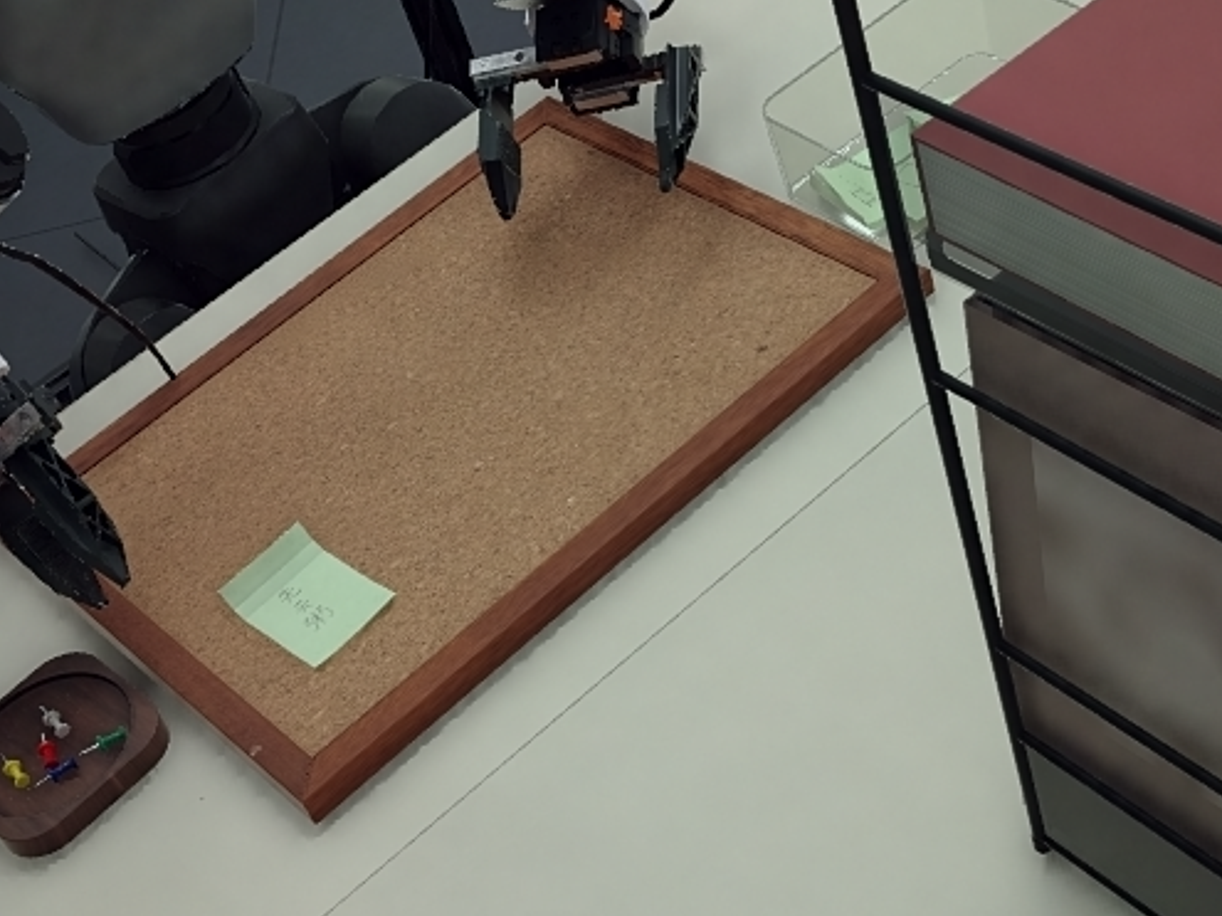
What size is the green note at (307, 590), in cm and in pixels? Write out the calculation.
True size: about 5.0 cm
Edges: (264, 634), (338, 560)
Apparent size = sqrt((338 - 264)^2 + (634 - 560)^2) = 105 px
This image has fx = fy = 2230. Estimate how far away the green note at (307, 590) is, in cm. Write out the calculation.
Depth = focal length * true size / apparent size = 2230 * 5.0 / 105 = 106.2 cm
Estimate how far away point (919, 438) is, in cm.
102.6
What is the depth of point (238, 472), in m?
1.120
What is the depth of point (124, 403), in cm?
120.8
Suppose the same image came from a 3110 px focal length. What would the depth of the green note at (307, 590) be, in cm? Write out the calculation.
Depth = focal length * true size / apparent size = 3110 * 5.0 / 105 = 148.1 cm
